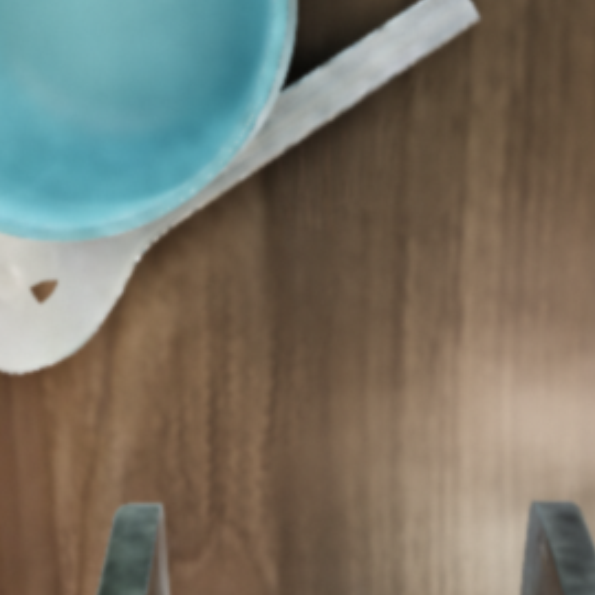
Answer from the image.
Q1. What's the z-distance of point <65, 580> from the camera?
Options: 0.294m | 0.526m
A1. 0.294m

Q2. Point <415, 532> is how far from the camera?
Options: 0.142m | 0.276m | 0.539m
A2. 0.276m

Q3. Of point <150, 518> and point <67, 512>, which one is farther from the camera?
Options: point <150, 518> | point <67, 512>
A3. point <67, 512>

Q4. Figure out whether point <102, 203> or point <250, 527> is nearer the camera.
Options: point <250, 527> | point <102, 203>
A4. point <102, 203>

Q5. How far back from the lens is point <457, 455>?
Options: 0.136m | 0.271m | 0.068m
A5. 0.271m

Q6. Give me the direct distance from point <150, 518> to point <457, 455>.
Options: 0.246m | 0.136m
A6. 0.136m

